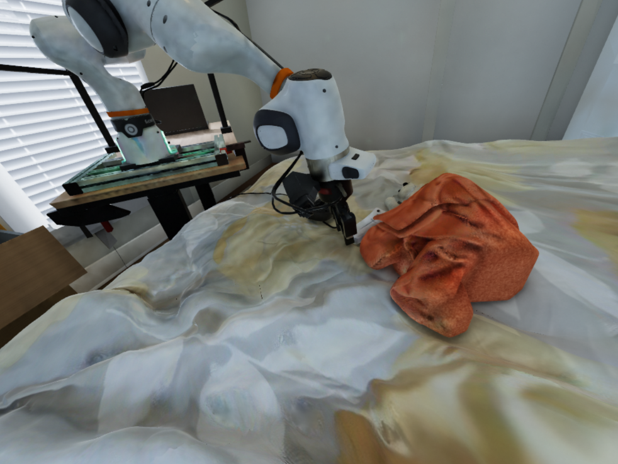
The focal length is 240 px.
Input: Which is nearer to us in this shot, pixel (153, 415) or the orange cloth @ (476, 238)?
Output: pixel (153, 415)
Input: Give me the range from the camera to pixel (313, 396). (in cm) No need to be exact. Digits only.
Output: 31
Input: Which object, pixel (367, 228) or pixel (274, 152), has more distance to the camera?
Output: pixel (367, 228)
Input: Range to pixel (413, 278)? (in cm) No need to be exact. Digits only.
Output: 41
